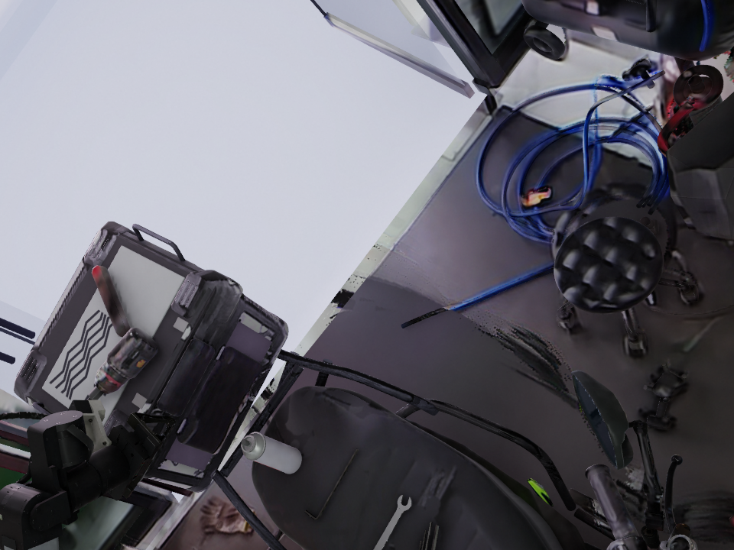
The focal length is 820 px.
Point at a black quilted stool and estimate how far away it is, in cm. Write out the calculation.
Position in the image: (607, 276)
Edges: (626, 217), (626, 327)
Size in pixels = 327 - 217 = 110 px
True size ~ 28.0 cm
Distance = focal length * true size / size in pixels = 820 * 28.0 / 110 = 208.7 cm
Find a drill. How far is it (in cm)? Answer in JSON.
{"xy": [125, 354], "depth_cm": 143.0}
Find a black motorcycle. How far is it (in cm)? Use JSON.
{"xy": [564, 527], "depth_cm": 158.3}
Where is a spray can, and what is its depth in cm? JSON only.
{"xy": [269, 450], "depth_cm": 150.3}
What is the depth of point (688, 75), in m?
2.131
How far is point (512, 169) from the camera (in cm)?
255.2
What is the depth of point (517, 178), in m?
2.548
